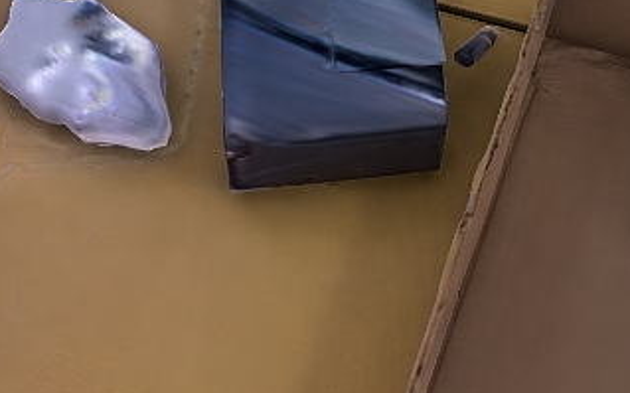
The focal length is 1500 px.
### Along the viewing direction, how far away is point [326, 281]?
Roughly 638 mm.

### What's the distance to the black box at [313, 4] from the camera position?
Roughly 634 mm.

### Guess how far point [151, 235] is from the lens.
Roughly 649 mm.

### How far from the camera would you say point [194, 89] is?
Roughly 676 mm.

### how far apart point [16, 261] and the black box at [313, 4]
Roughly 169 mm.

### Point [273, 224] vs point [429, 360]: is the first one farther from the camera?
Yep.

